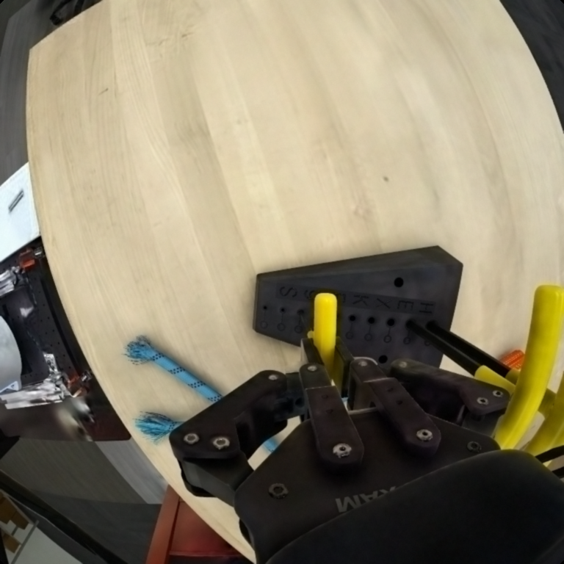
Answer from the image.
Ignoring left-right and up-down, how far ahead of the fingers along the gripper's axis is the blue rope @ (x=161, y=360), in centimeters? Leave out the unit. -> 9.2
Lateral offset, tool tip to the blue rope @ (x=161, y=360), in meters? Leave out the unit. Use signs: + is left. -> +0.143
